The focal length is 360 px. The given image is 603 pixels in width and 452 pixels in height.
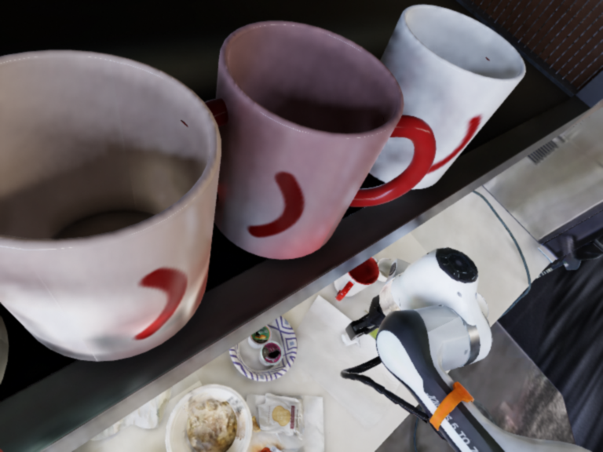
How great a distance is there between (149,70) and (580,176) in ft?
4.457

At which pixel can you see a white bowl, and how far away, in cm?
(173, 444), 64.7 cm

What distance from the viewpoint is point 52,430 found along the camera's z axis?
0.463ft

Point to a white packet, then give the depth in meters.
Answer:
(290,413), 0.761 meters

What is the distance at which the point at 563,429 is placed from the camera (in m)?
1.922

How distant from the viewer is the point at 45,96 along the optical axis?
0.426ft

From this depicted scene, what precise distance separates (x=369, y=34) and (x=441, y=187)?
0.209 m

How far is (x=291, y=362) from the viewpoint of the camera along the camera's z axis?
0.791 m

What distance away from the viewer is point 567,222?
3.956 feet

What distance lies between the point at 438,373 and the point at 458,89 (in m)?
0.395

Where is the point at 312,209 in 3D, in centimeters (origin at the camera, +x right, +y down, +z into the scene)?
(0.5, -0.8, 16.9)

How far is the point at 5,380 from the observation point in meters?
0.148

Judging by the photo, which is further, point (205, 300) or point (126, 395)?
point (205, 300)

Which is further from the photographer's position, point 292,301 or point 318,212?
point 292,301

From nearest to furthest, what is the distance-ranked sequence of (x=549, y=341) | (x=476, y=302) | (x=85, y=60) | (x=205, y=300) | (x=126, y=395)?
(x=85, y=60) → (x=126, y=395) → (x=205, y=300) → (x=476, y=302) → (x=549, y=341)

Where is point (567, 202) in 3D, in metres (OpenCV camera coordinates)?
(0.864, -0.078, 1.182)

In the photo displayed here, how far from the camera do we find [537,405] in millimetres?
1953

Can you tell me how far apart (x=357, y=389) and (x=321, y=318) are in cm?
18.1

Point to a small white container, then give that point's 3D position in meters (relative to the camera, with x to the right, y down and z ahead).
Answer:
(272, 353), at (-0.064, 0.276, 0.785)

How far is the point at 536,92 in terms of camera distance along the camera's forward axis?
1.444 ft

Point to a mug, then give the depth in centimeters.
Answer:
[287, 78], 19.8 centimeters
